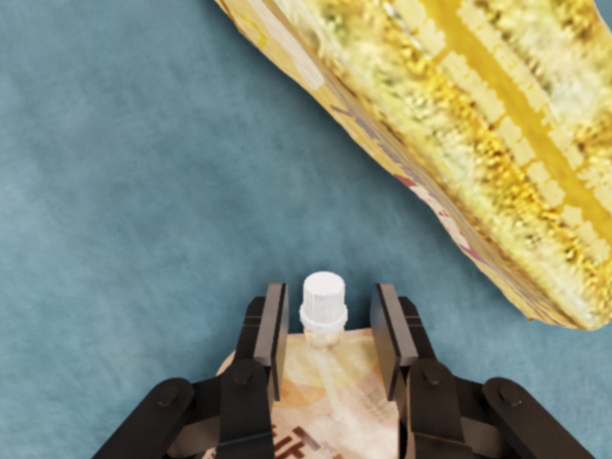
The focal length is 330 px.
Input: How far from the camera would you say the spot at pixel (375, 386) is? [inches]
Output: 5
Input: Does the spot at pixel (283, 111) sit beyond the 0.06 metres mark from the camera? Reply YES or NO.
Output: YES
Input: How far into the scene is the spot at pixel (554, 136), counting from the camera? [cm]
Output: 8
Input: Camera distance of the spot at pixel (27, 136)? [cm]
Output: 13
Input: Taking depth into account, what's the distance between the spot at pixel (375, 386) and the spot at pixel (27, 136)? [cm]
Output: 17
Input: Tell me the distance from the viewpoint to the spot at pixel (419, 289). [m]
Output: 0.14
